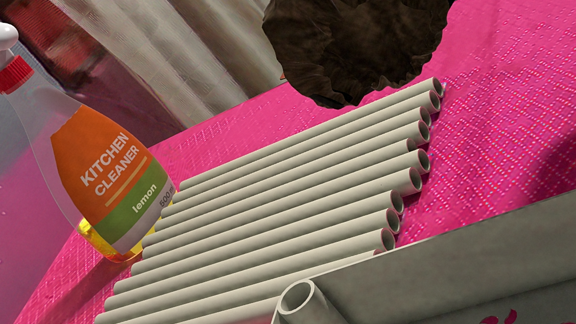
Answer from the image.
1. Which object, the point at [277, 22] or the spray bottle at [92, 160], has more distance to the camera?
It's the spray bottle at [92, 160].
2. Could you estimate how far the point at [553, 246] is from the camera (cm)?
It's about 36.5 cm away.
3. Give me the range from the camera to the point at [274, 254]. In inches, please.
Maybe 21.2 in.
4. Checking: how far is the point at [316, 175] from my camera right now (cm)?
Roughly 58.7 cm.
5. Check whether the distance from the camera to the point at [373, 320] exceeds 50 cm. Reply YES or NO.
NO
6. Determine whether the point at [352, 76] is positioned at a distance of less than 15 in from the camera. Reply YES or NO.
YES
